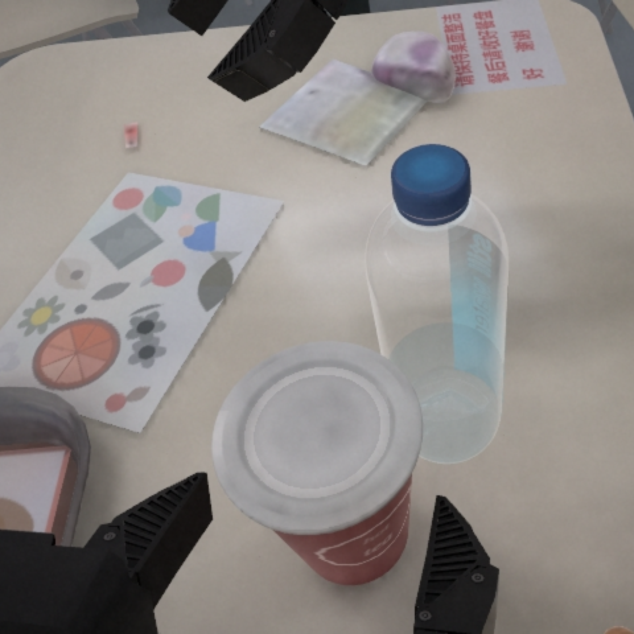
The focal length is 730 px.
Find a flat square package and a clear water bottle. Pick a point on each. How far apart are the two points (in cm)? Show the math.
Flat square package: pixel (322, 107), depth ≈ 63.9 cm
Clear water bottle: pixel (439, 330), depth ≈ 32.1 cm
Gap in the image plane ≈ 21.0 cm
Depth gap = 63.9 - 32.1 = 31.8 cm
Straight-line distance = √(gap in the image plane² + depth gap²) = √(21.0² + 31.8²) = 38.1 cm
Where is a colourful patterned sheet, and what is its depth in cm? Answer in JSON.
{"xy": [171, 238], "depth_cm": 56.4}
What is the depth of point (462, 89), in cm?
65.5
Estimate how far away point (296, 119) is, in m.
0.635
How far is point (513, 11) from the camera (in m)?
0.725
